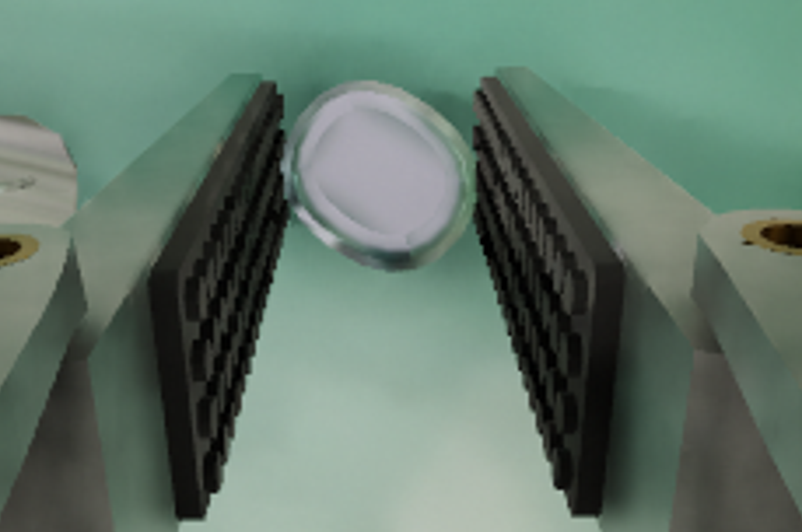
Question: Does the short grey cylinder stretch wider than 6 centimeters?
Answer: No

